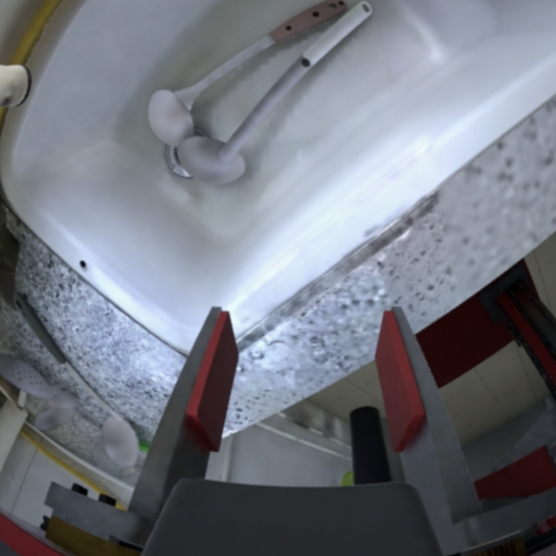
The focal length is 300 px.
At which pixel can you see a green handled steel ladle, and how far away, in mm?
[48,418], 436 mm

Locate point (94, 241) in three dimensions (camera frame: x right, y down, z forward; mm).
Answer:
(-199, -41, 279)

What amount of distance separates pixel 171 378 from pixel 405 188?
343 millimetres

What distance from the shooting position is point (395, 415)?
74 mm

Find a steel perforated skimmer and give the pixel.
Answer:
(25, 385)

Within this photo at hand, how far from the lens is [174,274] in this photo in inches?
13.43

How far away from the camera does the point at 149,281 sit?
30.8 centimetres

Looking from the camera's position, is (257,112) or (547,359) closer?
(257,112)

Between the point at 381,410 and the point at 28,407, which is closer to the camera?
the point at 28,407

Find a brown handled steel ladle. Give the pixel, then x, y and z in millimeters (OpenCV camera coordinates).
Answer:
(164,109), at (-142, -204, 305)

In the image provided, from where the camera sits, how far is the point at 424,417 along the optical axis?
0.196 ft

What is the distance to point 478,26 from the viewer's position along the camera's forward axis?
22.7 centimetres

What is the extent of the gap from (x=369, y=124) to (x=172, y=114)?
0.24m

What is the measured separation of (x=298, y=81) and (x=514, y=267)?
0.85 metres

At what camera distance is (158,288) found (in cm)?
31.2

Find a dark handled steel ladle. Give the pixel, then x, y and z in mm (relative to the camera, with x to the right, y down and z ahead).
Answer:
[122, 441], at (-302, 299, 450)

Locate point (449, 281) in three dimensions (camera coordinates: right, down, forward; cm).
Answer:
(15.9, 0.2, 24.5)

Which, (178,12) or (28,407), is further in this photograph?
(28,407)

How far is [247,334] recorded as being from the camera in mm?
300

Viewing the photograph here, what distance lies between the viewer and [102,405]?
424mm

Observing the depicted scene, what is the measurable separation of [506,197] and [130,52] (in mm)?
421
